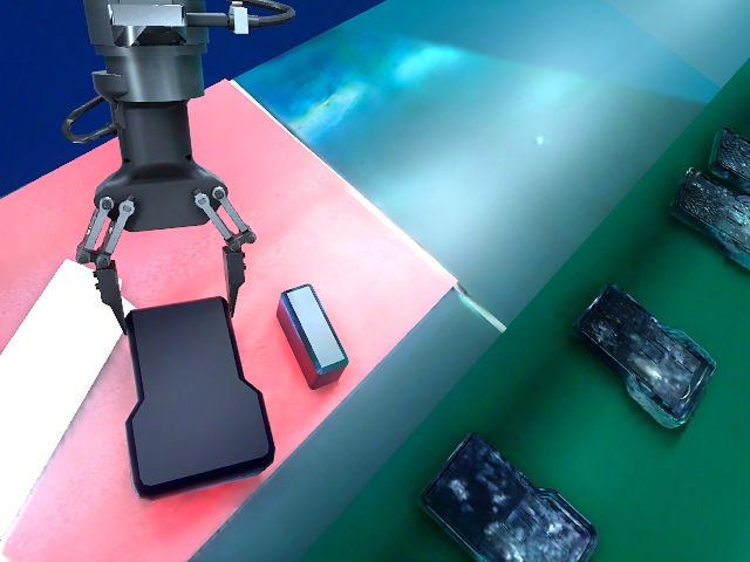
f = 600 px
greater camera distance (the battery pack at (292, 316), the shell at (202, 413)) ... battery pack
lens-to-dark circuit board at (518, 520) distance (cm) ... 52
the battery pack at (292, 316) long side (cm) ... 9
